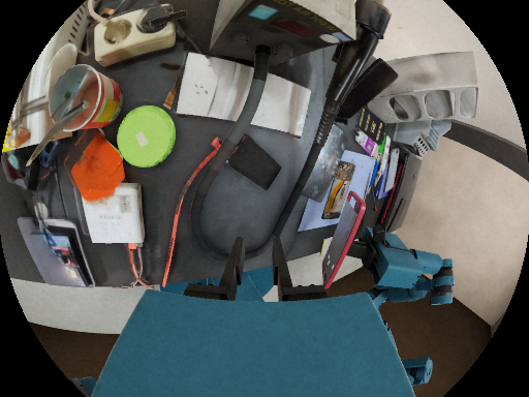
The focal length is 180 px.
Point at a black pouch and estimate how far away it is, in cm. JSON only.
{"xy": [255, 156], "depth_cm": 28.2}
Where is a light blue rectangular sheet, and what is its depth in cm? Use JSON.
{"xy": [352, 157], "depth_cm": 40.1}
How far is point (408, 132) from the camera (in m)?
0.43
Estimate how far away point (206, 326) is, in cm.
7.1
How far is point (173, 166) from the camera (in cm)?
23.8
